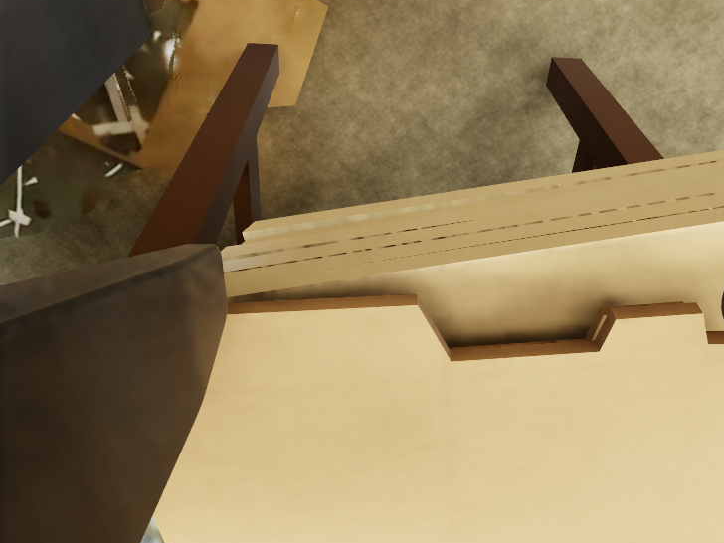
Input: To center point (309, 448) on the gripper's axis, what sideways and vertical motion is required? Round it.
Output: Left by 3 cm, down by 5 cm.
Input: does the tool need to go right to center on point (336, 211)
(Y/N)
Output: N.
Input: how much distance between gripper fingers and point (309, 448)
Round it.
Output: 6 cm.
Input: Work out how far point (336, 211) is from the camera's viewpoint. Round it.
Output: 15 cm.
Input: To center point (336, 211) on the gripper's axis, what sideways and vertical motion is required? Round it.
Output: Left by 2 cm, down by 2 cm.
